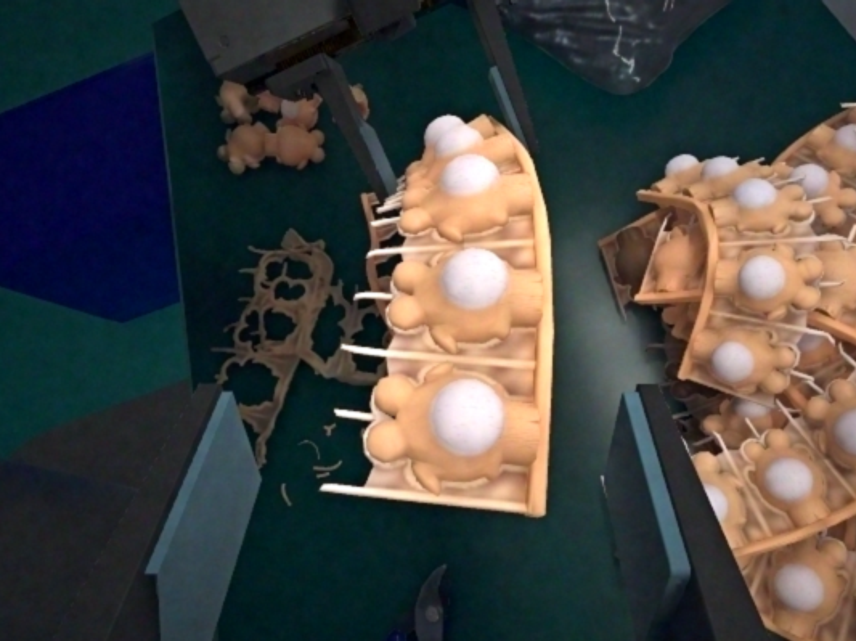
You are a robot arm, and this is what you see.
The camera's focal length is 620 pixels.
Question: how far ahead along the gripper direction is point (x=514, y=26)
1. 23.0 cm 2. 44.5 cm
Answer: 2

Question: distance camera point (x=800, y=156)
1. 35.3 cm 2. 60.9 cm
Answer: 1

Question: Are the gripper fingertips closer than 60 cm to point (x=813, y=195)?
1. No 2. Yes
Answer: 2

Question: Quick one: lateral offset from the jaws to point (x=800, y=156)?
1. right: 19.6 cm 2. left: 19.6 cm
Answer: 1

Question: In which direction and by how much should the end effector translate sideways to align with point (x=514, y=26)?
1. right: 4.5 cm 2. left: 4.5 cm
Answer: 1

